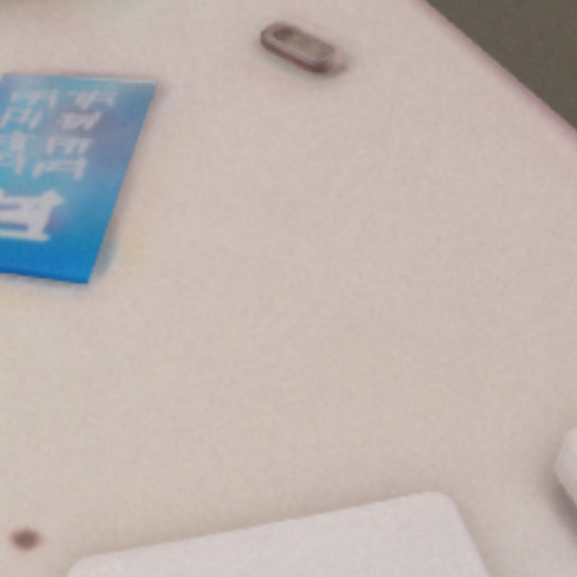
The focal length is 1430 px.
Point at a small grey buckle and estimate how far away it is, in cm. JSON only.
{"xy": [329, 66], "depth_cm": 77.6}
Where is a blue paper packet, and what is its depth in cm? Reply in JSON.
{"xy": [16, 181], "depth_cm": 70.3}
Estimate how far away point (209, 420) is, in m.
0.599
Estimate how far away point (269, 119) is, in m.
0.751
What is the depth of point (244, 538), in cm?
52.3
